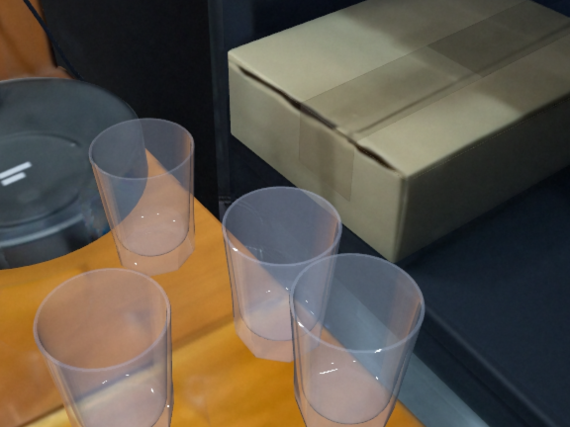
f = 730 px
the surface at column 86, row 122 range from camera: 43.7 cm
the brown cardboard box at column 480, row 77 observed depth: 42.9 cm
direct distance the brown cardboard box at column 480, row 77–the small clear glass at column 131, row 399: 27.5 cm
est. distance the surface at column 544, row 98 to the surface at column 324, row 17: 15.1 cm
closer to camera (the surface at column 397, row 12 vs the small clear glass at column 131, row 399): The small clear glass at column 131, row 399
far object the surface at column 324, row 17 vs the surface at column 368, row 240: The surface at column 324, row 17
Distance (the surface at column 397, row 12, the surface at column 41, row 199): 26.1 cm
